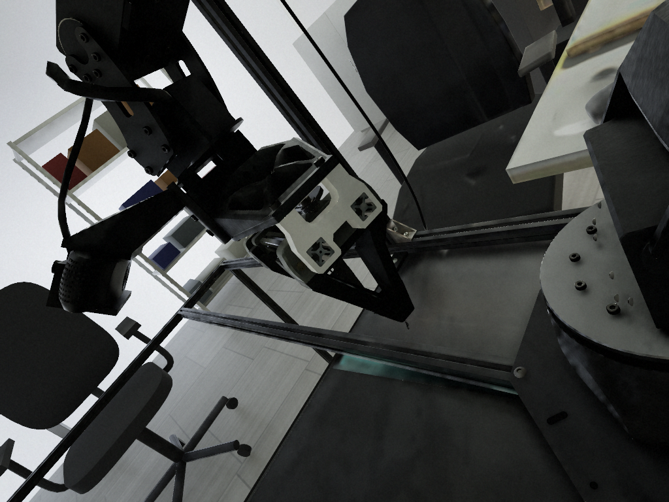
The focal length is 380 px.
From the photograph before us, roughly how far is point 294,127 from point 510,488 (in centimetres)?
39.8

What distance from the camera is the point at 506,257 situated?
396mm

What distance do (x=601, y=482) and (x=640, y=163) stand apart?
0.164 metres

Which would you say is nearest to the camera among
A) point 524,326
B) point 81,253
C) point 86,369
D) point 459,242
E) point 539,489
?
point 81,253

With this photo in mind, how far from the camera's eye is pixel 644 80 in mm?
149

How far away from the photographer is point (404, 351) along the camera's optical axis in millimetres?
370

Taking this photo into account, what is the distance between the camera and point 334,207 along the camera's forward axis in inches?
6.86

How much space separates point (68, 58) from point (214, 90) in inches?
2.86

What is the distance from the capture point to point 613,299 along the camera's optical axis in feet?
0.605

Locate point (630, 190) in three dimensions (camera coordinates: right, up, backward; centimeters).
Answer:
(11.9, 2.4, -15.2)

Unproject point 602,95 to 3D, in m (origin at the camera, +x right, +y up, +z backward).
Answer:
(0.329, 0.191, -0.466)

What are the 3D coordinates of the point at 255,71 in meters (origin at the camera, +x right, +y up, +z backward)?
(-0.088, 0.201, -0.424)

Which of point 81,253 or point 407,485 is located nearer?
point 81,253

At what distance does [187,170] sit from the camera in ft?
0.670

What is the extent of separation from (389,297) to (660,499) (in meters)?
0.159

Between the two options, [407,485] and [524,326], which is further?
[524,326]

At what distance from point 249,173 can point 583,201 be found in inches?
61.63

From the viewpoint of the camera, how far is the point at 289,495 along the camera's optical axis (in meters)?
0.351

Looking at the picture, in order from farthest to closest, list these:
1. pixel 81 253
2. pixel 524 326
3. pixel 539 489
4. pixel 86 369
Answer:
pixel 86 369 → pixel 524 326 → pixel 539 489 → pixel 81 253

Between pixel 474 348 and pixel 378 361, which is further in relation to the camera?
pixel 378 361

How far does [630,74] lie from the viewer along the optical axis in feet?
0.537

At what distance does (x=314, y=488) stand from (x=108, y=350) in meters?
1.724

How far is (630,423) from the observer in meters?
0.194
